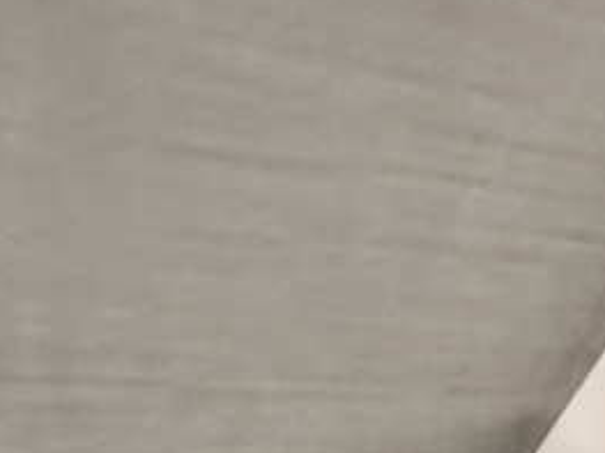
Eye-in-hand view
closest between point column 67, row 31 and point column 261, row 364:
point column 67, row 31
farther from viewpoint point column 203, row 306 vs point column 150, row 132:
point column 203, row 306
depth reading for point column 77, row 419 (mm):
168
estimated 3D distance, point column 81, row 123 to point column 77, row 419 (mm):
63
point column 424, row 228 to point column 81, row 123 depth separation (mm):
31
